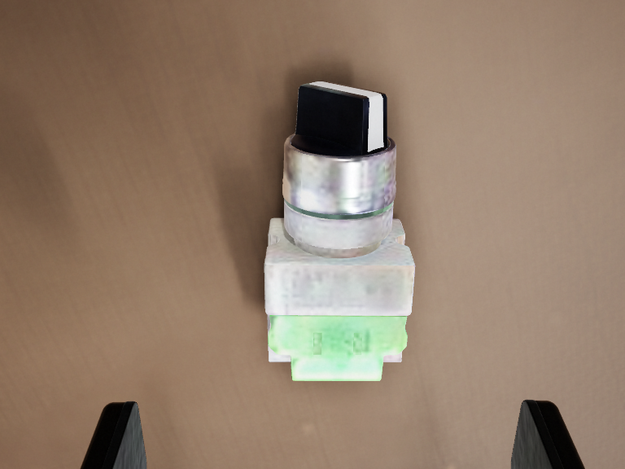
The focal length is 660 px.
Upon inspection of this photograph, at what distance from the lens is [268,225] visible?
0.617ft

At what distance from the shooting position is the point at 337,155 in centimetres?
15.1

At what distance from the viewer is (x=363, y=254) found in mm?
164

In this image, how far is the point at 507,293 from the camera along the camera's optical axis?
200 millimetres

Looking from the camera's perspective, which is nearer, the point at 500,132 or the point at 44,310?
the point at 500,132

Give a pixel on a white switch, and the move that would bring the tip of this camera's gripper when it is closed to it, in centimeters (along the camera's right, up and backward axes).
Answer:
[334, 197], offset (0.1, 4.7, -0.5)

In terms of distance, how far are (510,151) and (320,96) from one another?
5.8 cm

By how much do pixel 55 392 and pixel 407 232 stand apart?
0.125 meters

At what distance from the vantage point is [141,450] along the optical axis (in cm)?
13.9

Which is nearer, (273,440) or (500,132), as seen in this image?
(500,132)

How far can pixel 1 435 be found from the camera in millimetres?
223

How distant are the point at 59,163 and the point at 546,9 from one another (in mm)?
133

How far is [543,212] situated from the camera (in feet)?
0.616

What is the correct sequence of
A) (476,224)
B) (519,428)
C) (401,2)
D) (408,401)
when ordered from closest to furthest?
(519,428), (401,2), (476,224), (408,401)

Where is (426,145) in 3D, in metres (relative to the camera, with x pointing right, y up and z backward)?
(0.031, 0.024, -0.178)

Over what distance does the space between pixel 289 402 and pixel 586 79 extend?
0.132 meters

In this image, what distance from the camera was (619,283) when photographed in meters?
0.199

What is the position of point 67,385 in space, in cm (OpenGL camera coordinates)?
(-8.0, -4.9, -21.4)
